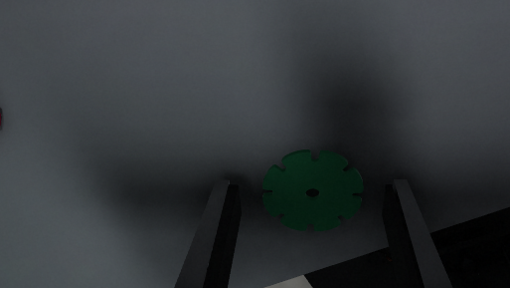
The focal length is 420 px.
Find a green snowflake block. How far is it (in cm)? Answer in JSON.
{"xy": [332, 163], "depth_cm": 13.3}
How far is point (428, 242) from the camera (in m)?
0.110
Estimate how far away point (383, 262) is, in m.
0.684
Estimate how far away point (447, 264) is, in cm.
60.7
